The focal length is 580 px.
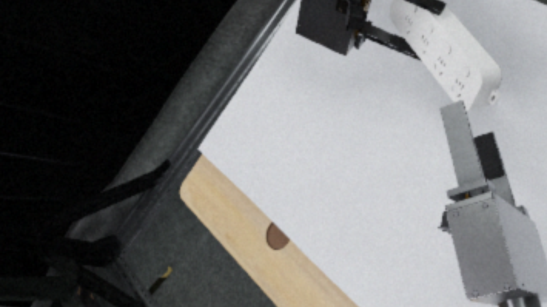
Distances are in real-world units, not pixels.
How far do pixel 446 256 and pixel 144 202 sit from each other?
4.768 ft

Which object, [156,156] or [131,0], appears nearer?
[131,0]

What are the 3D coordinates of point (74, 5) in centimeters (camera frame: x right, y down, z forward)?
(-57.3, -43.1, 176.8)

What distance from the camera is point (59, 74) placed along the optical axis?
1.869 meters

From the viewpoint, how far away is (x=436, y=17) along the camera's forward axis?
716 millimetres

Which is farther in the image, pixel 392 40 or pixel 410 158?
pixel 410 158

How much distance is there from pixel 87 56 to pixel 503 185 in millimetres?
1511

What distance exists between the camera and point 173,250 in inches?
78.59

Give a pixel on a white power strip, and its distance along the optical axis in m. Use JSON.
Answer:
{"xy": [473, 68], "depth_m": 0.668}

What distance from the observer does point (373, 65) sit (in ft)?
3.029

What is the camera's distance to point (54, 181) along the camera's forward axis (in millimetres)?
2103

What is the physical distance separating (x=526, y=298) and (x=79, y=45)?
1602 mm

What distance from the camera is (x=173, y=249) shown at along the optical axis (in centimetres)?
199.8

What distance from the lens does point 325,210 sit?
2.965ft

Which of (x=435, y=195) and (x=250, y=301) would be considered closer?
(x=435, y=195)

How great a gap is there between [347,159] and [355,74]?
14.3 centimetres

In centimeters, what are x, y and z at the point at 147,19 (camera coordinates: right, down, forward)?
(-39.7, -42.8, 190.9)

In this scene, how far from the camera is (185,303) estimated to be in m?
1.902
